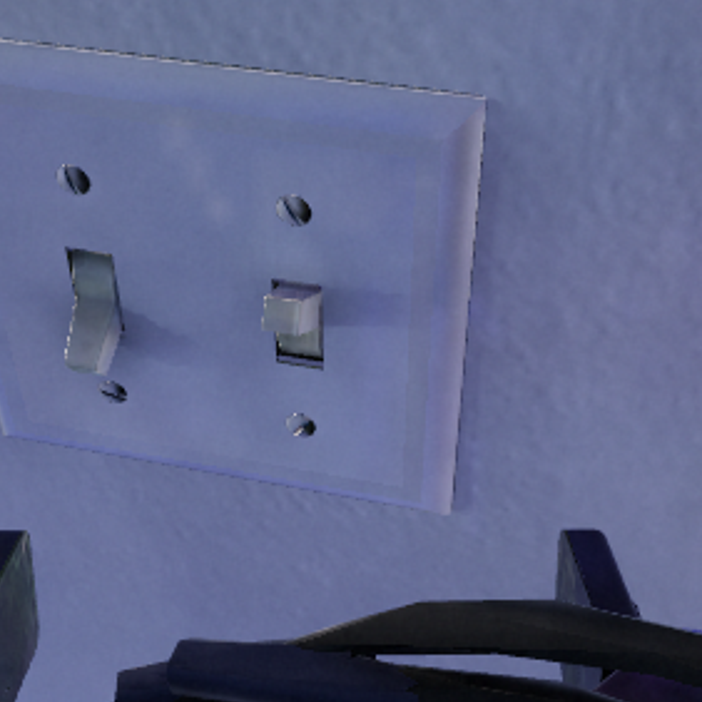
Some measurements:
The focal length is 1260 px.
From the viewpoint of this photo, the light switch toggle at 100,294 is 27.2 centimeters away.
Measured from the camera, the spot at pixel 125,436 is 30.2 centimeters away.
The real-world distance between the spot at pixel 125,436 and the spot at pixel 364,65 is approximately 12.0 centimeters.
Comparing how far the spot at pixel 324,496 and the spot at pixel 364,65 are from the camera, the farther is the spot at pixel 324,496.
The vector from the light switch toggle at 100,294 to the spot at pixel 434,521 has a length of 9.7 centimeters.
Seen from the camera, the spot at pixel 260,566 lies at a depth of 33.4 centimeters.
The straight-line distance between the spot at pixel 150,466 and the spot at pixel 163,1 is 13.0 centimeters.
The distance between the camera and the spot at pixel 163,1 comes out to 22.6 centimeters.
